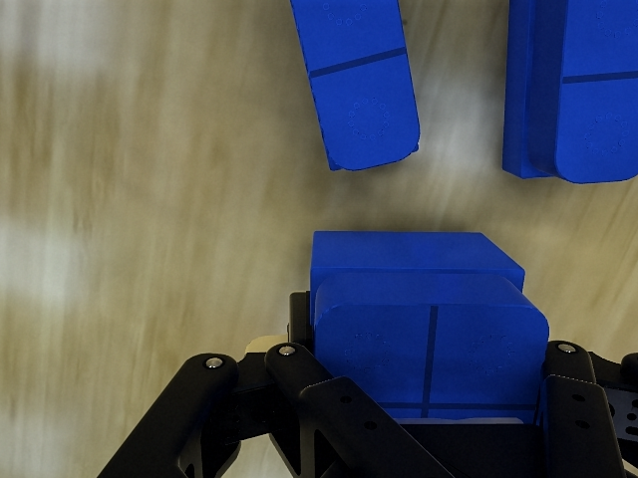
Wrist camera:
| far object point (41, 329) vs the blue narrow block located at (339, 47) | point (41, 329) |
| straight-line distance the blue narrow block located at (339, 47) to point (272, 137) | 5.5 cm |
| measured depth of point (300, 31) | 12.5 cm |
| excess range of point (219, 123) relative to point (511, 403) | 5.2 cm |
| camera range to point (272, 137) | 17.3 cm |
